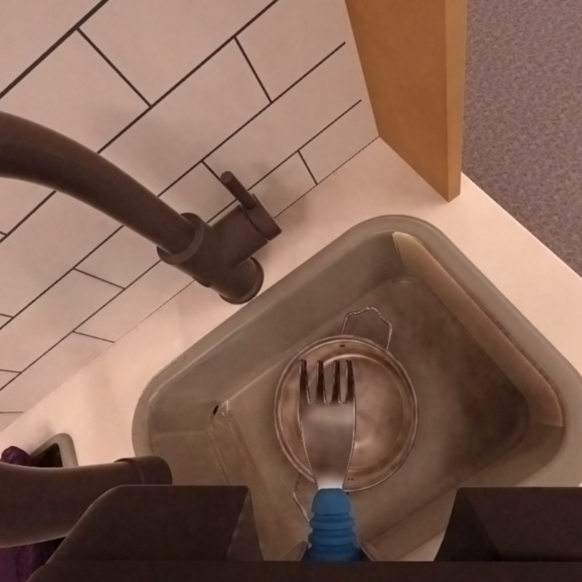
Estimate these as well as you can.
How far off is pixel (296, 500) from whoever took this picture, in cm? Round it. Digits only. 23
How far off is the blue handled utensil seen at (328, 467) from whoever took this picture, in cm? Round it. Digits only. 14
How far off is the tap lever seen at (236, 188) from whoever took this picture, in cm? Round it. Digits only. 20
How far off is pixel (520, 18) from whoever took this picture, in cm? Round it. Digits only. 99
